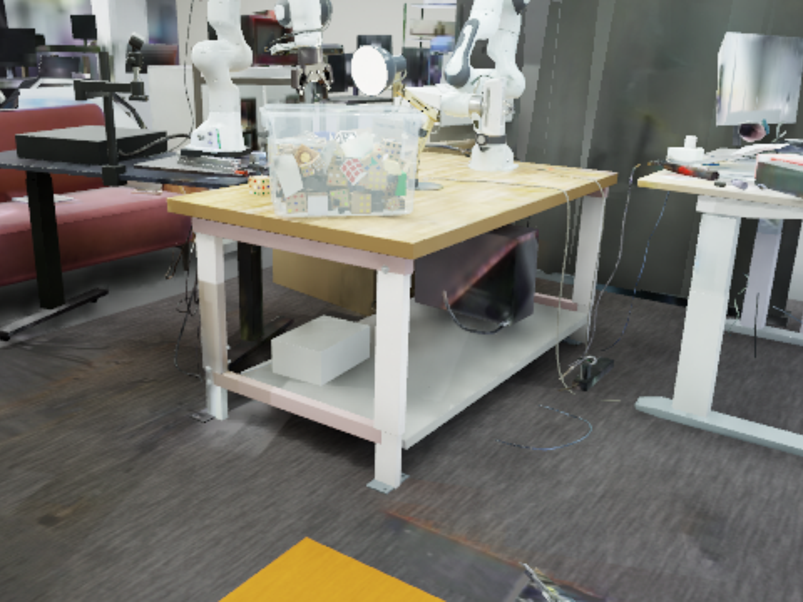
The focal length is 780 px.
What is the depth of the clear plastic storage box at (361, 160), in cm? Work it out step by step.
Actual span ≈ 40.9 cm
Edge pixels: (269, 160), (416, 160)
Apparent span = 416 - 269 = 147 px
Distance from the camera = focal length * actual span / apparent span = 780 * 40.9 / 147 = 217.0 cm
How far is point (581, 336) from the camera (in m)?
3.362
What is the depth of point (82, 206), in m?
3.715
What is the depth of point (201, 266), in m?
2.468
